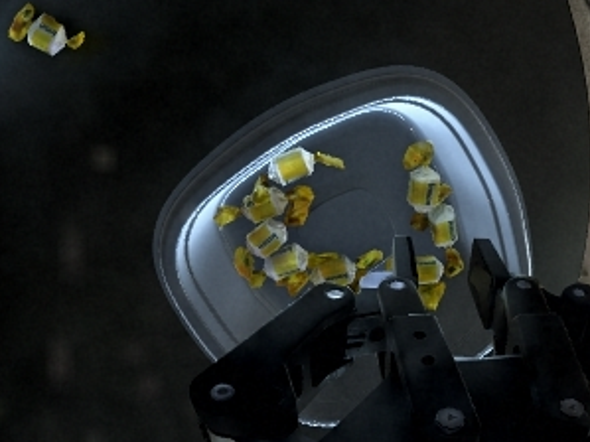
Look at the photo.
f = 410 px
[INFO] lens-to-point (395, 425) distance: 74 mm.
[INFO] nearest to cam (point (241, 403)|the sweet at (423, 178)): Point (241, 403).
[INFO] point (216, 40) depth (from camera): 195 mm.
